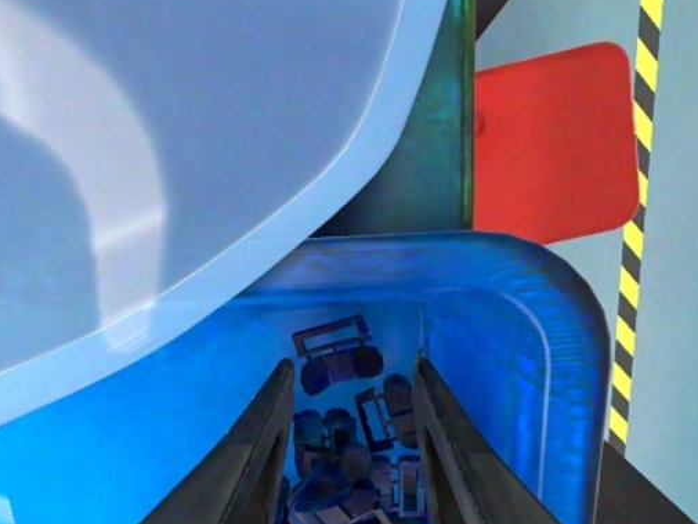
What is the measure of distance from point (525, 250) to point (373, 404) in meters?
0.082

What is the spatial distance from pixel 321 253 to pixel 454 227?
0.061 metres

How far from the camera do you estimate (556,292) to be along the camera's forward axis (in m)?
0.065

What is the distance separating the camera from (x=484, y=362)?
8.5 centimetres

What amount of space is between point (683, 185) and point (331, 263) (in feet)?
4.010

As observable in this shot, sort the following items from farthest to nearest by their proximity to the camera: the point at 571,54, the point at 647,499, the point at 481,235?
the point at 571,54
the point at 647,499
the point at 481,235

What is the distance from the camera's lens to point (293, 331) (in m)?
0.108

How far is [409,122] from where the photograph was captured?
97 mm

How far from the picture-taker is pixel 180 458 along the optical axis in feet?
0.390

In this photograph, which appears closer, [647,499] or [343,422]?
[343,422]

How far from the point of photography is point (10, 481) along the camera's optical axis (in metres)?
0.121

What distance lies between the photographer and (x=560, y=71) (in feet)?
1.126

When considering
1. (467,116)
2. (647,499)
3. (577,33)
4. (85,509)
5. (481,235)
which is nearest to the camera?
(481,235)

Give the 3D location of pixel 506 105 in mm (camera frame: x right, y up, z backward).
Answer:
(198, 198, -351)

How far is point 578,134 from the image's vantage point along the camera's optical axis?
358 mm

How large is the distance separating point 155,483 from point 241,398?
2.08 inches

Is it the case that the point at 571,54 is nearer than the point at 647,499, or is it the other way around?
the point at 647,499

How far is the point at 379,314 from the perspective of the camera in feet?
0.349

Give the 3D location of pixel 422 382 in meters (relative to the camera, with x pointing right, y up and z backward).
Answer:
(0.022, -0.035, -0.086)

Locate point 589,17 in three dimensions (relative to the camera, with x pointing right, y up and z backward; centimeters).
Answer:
(62.5, 63.8, -71.3)

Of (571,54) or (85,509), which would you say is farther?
(571,54)

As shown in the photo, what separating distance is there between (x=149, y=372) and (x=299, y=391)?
0.057 meters

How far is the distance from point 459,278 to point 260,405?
60 millimetres
